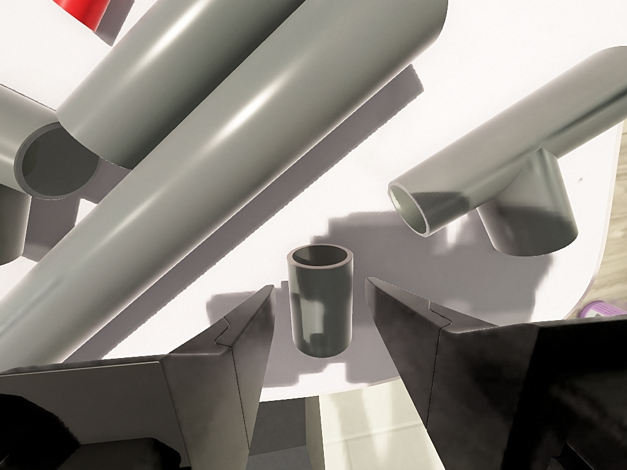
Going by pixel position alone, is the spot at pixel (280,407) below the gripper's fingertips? yes
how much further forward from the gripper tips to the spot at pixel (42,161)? 0.8 centimetres
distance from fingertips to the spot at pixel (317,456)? 21.6 centimetres
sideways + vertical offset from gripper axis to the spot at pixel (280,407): 3.0 centimetres left / 14.6 centimetres down
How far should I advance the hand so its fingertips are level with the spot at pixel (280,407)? 5.2 centimetres
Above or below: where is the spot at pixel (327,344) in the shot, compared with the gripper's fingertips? below
